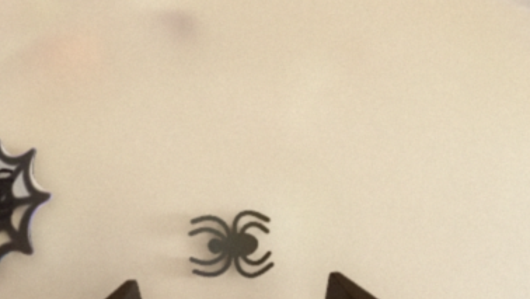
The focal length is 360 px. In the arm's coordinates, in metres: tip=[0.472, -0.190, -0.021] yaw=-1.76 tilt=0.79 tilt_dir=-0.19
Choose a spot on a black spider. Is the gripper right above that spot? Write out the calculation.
Black spider: pixel (237, 243)
Going straight down, the gripper lands at: (233, 293)
Error right in the picture ≈ 0.003 m
Error up in the picture ≈ 0.019 m
Picture right, in the arm's axes = (cos(yaw), sin(yaw)) = (cos(-1.76), sin(-1.76)) = (-0.188, -0.982)
Picture up, in the arm's axes = (-sin(yaw), cos(yaw)) = (0.982, -0.188)
Move = error right * picture right + error up * picture up = 0.003 * (-0.188, -0.982) + 0.019 * (0.982, -0.188) = (0.018, -0.007) m
New position = tip + move = (0.472, -0.190) + (0.018, -0.007) = (0.490, -0.197) m
Length of the move = sqrt(0.018^2 + (-0.007)^2) = 0.019 m
Lined up (within 0.02 m)? 0.019 < 0.02, so yes
